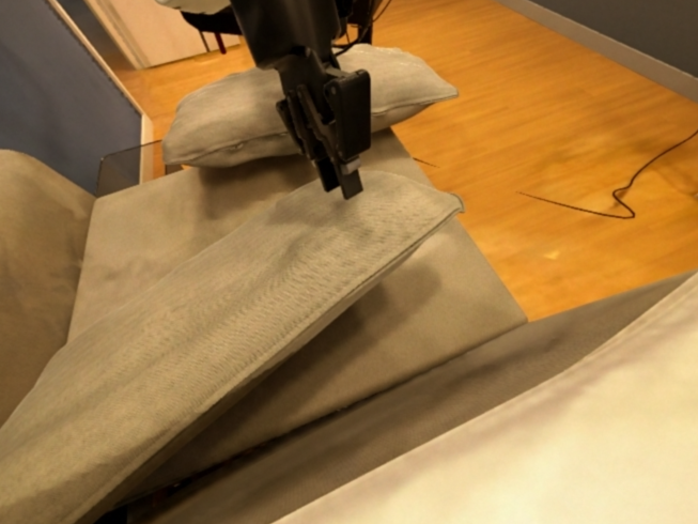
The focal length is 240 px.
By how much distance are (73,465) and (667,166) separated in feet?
7.098

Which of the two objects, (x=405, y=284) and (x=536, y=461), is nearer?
(x=536, y=461)

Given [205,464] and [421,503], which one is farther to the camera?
[205,464]

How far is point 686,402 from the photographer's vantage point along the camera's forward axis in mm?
114

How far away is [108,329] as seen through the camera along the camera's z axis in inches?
11.92

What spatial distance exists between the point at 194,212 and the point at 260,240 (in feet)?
1.457

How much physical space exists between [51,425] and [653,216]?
188.7 centimetres

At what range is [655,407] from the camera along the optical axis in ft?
0.381

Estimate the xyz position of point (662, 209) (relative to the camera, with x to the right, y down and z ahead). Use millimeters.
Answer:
(1360, -253, 1166)

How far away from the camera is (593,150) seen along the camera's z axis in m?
1.319

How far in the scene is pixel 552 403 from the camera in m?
0.133

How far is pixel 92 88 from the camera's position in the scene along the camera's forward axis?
3.473ft

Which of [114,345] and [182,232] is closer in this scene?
[114,345]

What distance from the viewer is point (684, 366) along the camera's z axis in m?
0.126

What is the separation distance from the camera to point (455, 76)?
1627mm

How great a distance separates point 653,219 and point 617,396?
1.578m

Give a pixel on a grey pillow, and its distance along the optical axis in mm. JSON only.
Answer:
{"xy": [151, 341], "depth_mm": 266}

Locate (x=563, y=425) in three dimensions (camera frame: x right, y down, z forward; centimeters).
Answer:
(9.4, 7.1, 12.2)
